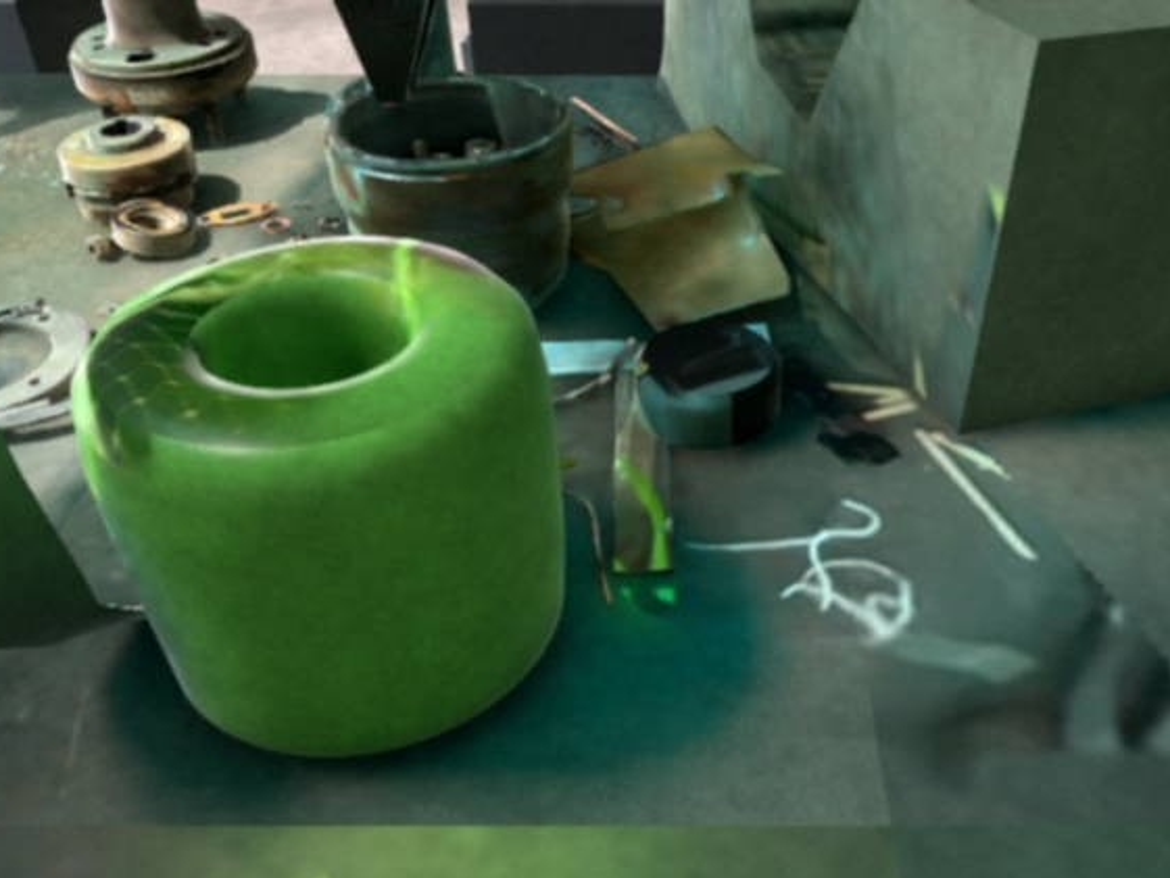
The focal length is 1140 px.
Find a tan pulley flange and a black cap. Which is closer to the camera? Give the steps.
Tan pulley flange: at (136, 161), depth ≈ 51.6 cm
Black cap: at (674, 401), depth ≈ 39.4 cm
Depths: 39.4 < 51.6
Closer: black cap
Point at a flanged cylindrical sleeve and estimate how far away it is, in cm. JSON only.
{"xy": [147, 78], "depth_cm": 57.4}
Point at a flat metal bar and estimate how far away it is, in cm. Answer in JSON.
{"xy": [641, 534], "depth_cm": 36.7}
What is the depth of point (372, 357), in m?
0.311
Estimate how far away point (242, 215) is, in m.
0.540
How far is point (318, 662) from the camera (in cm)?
27.2
